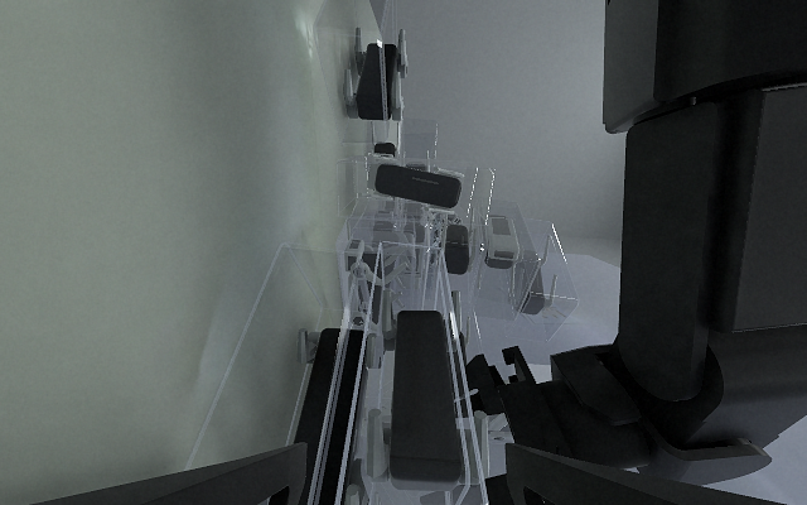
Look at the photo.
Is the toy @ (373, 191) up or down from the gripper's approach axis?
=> Up.
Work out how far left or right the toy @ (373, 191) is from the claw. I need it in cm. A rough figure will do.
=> Left 3 cm.
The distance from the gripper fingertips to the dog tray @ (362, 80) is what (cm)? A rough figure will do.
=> 26 cm.
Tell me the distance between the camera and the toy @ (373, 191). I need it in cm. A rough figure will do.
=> 26 cm.
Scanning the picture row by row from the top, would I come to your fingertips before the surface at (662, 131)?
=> No.
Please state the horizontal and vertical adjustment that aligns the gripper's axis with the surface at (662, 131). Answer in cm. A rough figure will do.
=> Right 12 cm / up 14 cm.
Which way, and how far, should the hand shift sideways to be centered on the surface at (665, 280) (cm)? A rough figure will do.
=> Right 13 cm.
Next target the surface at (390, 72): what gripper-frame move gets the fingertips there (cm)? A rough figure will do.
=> Left 2 cm / up 30 cm / forward 14 cm.
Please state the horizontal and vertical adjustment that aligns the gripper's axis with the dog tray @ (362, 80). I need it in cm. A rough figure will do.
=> Left 4 cm / up 24 cm.
